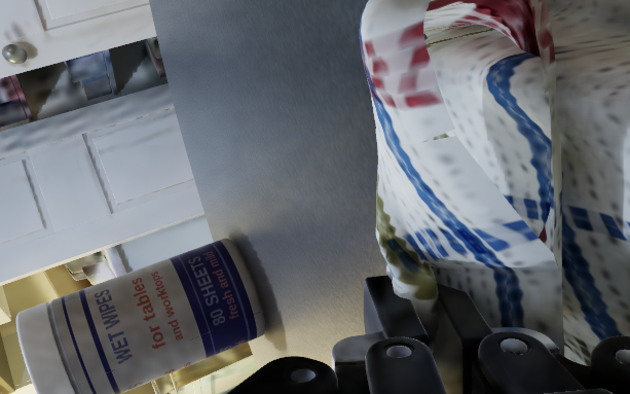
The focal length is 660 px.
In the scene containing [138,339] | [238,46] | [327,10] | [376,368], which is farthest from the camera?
[138,339]

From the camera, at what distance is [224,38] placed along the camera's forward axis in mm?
442

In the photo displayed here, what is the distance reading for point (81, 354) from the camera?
577 mm

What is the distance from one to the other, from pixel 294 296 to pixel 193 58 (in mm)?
215

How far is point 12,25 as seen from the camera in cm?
187.2

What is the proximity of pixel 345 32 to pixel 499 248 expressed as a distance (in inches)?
6.20

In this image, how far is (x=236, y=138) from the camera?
505 millimetres

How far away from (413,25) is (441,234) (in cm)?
4.7

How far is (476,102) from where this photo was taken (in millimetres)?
153

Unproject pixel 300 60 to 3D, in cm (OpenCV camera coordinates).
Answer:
(-0.7, -6.8, 32.8)

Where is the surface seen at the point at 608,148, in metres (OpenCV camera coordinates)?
(0.055, -0.009, 0.126)

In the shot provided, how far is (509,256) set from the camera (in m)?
0.138

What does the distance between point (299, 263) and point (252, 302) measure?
7.32 inches

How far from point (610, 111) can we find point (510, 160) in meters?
0.031

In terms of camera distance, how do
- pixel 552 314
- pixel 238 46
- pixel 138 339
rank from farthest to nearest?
pixel 138 339 → pixel 238 46 → pixel 552 314

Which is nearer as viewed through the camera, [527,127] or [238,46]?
[527,127]

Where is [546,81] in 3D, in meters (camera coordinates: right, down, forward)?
(0.044, -0.022, 0.129)

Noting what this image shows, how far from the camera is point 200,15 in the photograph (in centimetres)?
48.0

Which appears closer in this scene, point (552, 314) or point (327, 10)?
point (552, 314)

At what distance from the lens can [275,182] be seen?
0.445 m

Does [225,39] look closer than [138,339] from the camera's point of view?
Yes

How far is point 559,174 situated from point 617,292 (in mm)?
30

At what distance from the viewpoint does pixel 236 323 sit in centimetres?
62.9
